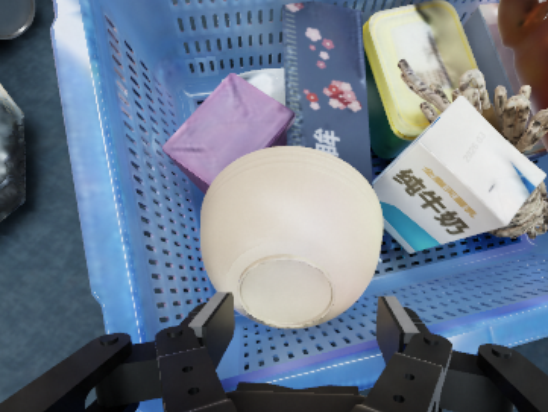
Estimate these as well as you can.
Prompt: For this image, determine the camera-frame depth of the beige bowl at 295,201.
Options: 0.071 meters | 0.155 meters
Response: 0.155 meters

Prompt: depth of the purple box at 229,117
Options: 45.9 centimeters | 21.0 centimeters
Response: 21.0 centimeters

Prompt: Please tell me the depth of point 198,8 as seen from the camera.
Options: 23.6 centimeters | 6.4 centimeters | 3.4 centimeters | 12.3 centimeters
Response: 23.6 centimeters

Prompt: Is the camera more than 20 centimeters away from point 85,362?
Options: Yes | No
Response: No

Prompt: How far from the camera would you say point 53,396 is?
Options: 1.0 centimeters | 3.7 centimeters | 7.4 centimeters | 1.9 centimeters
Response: 7.4 centimeters

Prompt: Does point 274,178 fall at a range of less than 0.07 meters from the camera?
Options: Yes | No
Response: No

